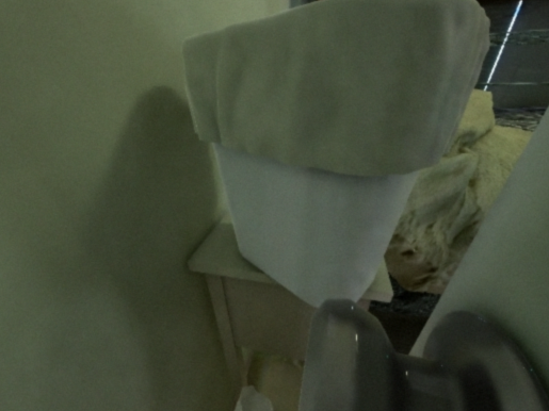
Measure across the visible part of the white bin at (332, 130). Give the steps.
Physical size ~ 21.3 cm
Opposite edges: (321, 0), (388, 244)
Size in the image = sqrt((388 - 321)**2 + (244 - 0)**2) = 253 px
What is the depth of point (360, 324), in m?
0.076
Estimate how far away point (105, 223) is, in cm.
21.6
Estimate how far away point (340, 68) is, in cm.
12.6
